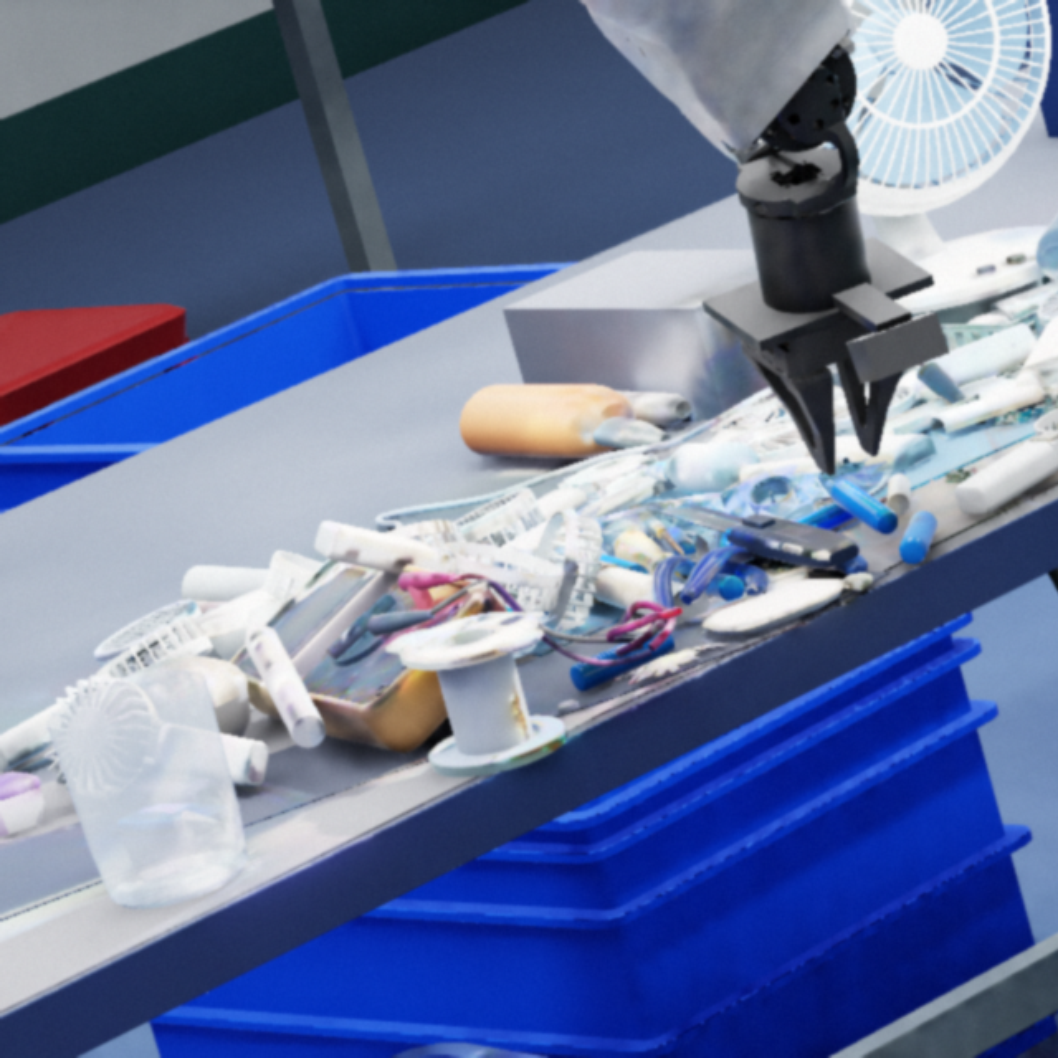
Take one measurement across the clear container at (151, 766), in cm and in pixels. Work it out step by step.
Physical size ≈ 7.4 cm
Edges: (78, 816), (227, 766)
Size in pixels = √((227 - 78)² + (816 - 766)²) = 157 px
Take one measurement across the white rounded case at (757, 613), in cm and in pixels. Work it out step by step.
Physical size ≈ 7.5 cm
Edges: (710, 631), (844, 581)
Size in pixels = √((844 - 710)² + (631 - 581)²) = 143 px
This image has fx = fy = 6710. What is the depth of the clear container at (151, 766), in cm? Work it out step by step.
Distance = focal length × physical size / size in pixels = 6710 × 7.4 / 157 = 316.3 cm
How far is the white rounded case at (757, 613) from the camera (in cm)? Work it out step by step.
Distance = focal length × physical size / size in pixels = 6710 × 7.5 / 143 = 351.9 cm
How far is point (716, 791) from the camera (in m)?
4.77
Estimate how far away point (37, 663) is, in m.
3.72
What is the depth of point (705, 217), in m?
4.44
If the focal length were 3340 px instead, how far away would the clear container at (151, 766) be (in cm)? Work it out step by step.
Distance = focal length × physical size / size in pixels = 3340 × 7.4 / 157 = 157.4 cm
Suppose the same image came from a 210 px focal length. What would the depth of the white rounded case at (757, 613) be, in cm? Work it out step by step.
Distance = focal length × physical size / size in pixels = 210 × 7.5 / 143 = 11.0 cm
